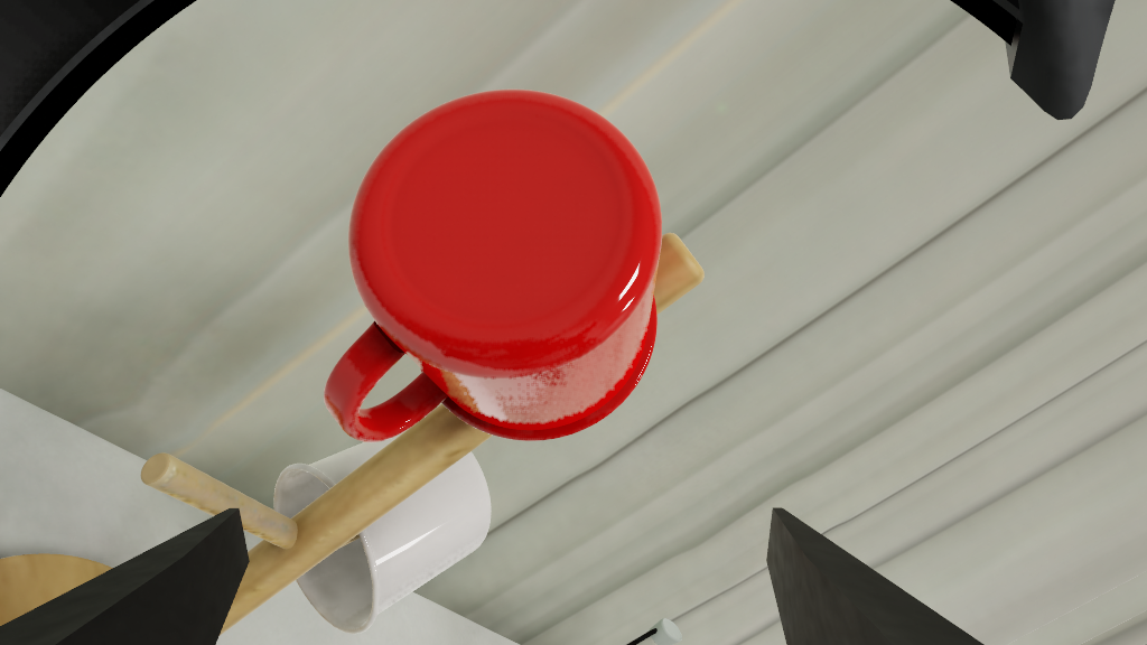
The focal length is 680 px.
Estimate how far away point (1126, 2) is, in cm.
36.0
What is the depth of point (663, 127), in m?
0.34
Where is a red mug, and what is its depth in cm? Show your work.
Location: (549, 224)
Edge pixels: (349, 260), (656, 277)
Size in pixels = √((656 − 349)² + (277 − 260)²) = 307 px
Actual size ≈ 6.3 cm
Depth = focal length × actual size / size in pixels = 680 × 6.3 / 307 = 14.0 cm
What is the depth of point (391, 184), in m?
0.14
